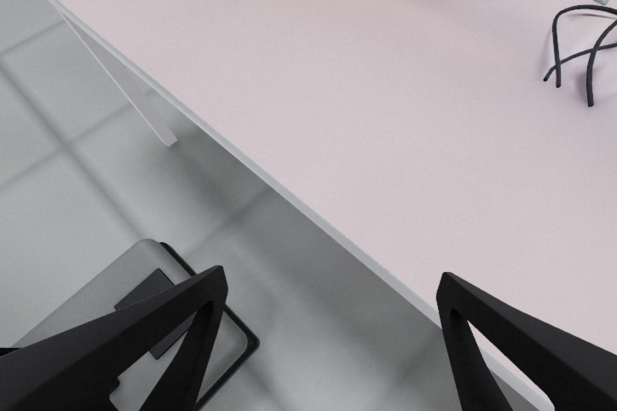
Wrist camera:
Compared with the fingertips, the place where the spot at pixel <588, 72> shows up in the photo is higher.
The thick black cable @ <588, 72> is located 342 mm from the end effector's fingertips.
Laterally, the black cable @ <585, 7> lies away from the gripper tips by 273 mm right.
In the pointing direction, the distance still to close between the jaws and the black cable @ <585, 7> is 330 mm.
